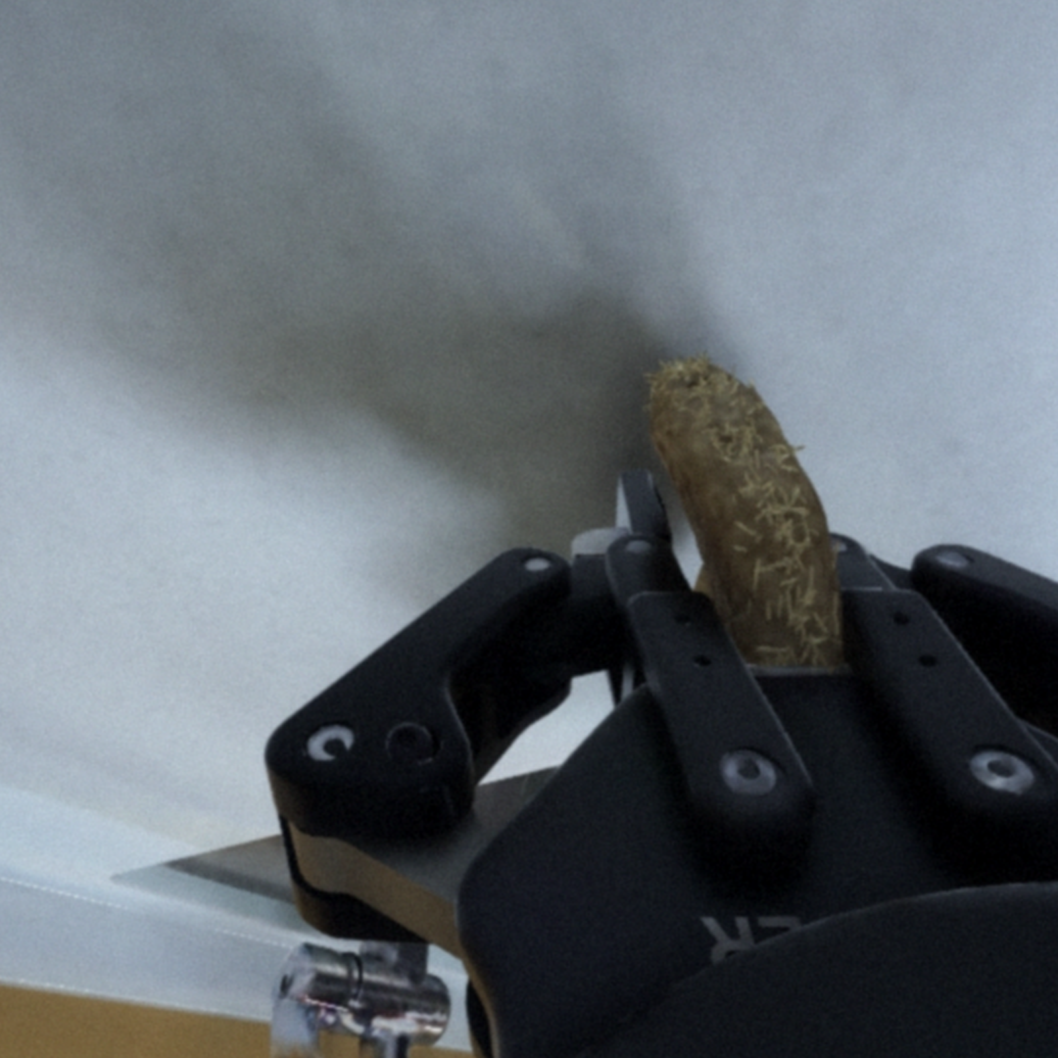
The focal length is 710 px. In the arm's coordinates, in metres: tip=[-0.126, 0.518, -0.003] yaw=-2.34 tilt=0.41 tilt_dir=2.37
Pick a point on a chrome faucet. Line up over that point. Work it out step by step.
Chrome faucet: pixel (339, 990)
Spot straight below the gripper: (680, 483)
Offset right in the image ≈ -0.167 m
Offset up in the image ≈ -0.401 m
Image right, in the arm's axes = (cos(yaw), sin(yaw)) = (cos(-2.34), sin(-2.34)) = (-0.696, -0.718)
Image up, in the arm's axes = (-sin(yaw), cos(yaw)) = (0.718, -0.696)
Move = offset right × image right + offset up × image up = -0.167 × (-0.696, -0.718) + (-0.401) × (0.718, -0.696) = (-0.172, 0.399) m
Goal = tip + move = (-0.126, 0.518) + (-0.172, 0.399) = (-0.298, 0.917) m
Length of the move = √((-0.172)² + 0.399²) = 0.434 m
Lined up before the move (within 0.02 m)? 0.434 ≥ 0.02, so no
